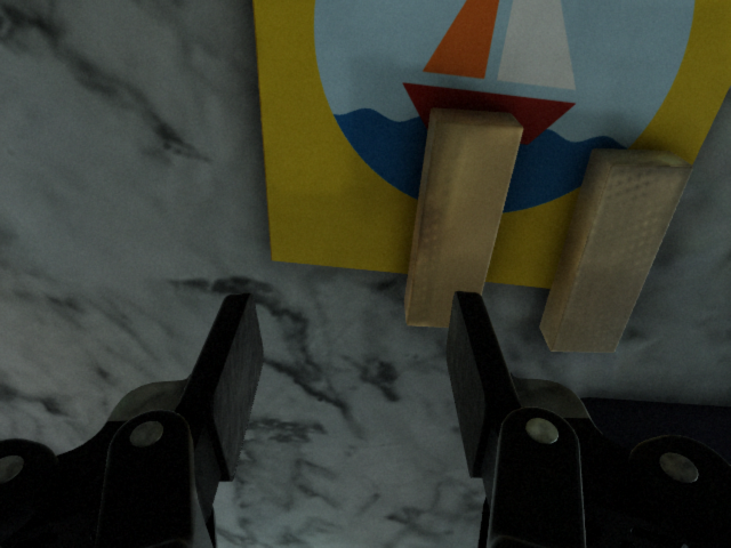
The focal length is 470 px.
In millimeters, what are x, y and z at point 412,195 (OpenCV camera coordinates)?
(16, -26, 160)

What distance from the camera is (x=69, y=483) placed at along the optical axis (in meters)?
0.072

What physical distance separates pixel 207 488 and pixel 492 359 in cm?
5.7

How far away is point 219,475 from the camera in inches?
3.52

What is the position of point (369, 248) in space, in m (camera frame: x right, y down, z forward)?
(0.001, -0.009, 0.172)

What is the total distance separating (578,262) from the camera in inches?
6.23

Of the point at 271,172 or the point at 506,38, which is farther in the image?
the point at 271,172

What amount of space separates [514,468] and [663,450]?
23 mm

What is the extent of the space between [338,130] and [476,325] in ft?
0.261

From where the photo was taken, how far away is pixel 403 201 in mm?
161

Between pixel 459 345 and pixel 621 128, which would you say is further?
pixel 621 128

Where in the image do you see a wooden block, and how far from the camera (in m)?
(468, 154), 0.137 m

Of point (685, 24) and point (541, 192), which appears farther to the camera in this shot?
point (541, 192)

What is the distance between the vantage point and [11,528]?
64mm

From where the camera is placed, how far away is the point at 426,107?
144 mm

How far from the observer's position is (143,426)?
0.074 metres

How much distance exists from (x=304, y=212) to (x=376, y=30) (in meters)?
0.062

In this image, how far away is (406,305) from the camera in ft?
0.583
